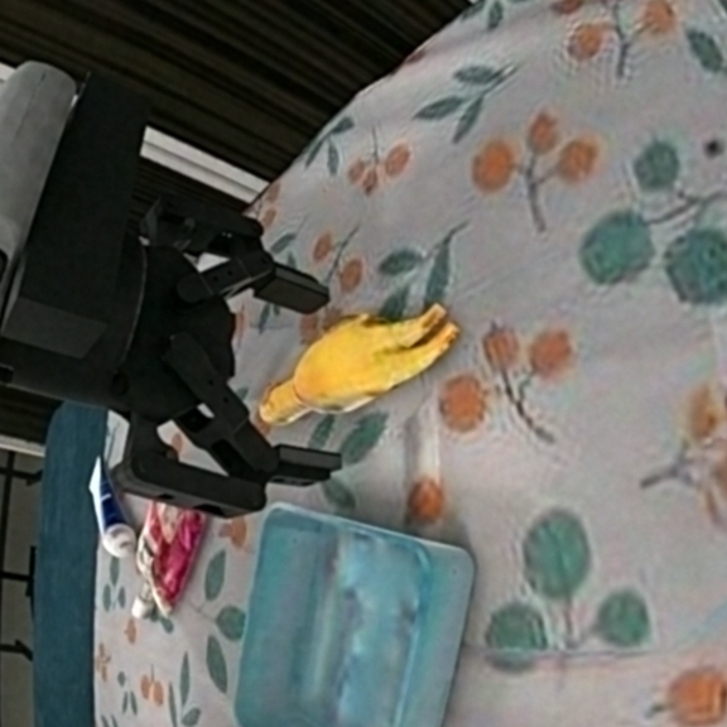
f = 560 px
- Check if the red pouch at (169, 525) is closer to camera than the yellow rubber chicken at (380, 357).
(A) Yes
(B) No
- (B)
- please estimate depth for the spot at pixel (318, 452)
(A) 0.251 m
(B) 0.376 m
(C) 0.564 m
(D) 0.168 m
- (A)
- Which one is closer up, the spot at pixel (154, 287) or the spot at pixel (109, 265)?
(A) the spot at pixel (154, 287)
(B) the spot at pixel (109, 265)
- (B)
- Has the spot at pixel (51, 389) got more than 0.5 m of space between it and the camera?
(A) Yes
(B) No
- (B)
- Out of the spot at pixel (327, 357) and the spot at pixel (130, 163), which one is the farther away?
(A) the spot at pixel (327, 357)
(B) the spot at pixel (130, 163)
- (A)
